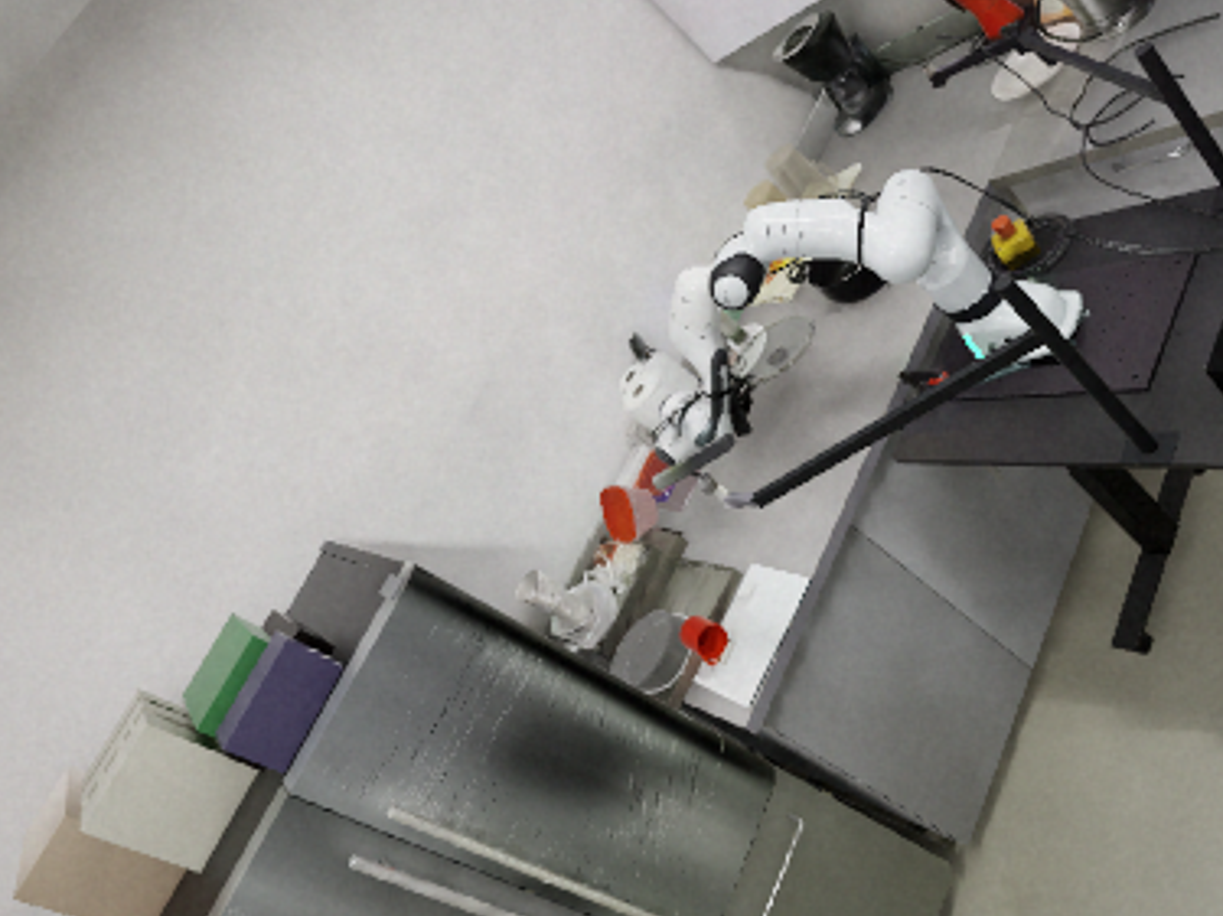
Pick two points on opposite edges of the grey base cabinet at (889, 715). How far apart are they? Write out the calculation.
True size ≈ 49.6 cm
Edge pixels: (851, 779), (955, 607)
Apparent size = √((955 − 851)² + (779 − 607)²) = 201 px
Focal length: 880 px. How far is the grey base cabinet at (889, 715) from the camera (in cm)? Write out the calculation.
Distance = focal length × true size ÷ apparent size = 880 × 49.6 ÷ 201 = 217.2 cm
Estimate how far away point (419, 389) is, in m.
2.272
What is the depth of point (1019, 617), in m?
2.294
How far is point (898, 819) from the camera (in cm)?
238.1
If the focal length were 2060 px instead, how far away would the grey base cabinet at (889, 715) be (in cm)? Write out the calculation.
Distance = focal length × true size ÷ apparent size = 2060 × 49.6 ÷ 201 = 508.3 cm
